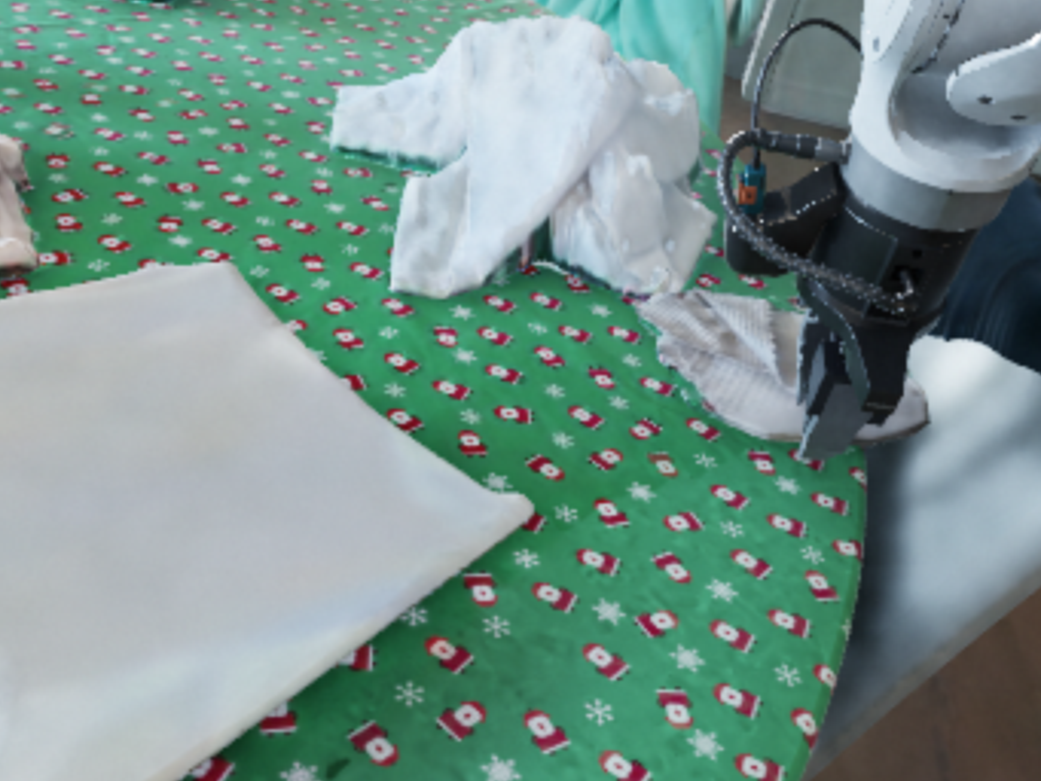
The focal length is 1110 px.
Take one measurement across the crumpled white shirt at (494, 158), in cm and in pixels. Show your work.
Real size ≈ 26.1 cm
Edges: (351, 158), (702, 158)
Size in the image = 702 − 351 = 351 px
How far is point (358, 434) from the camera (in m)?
0.563
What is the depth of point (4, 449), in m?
0.506
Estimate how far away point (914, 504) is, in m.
0.621
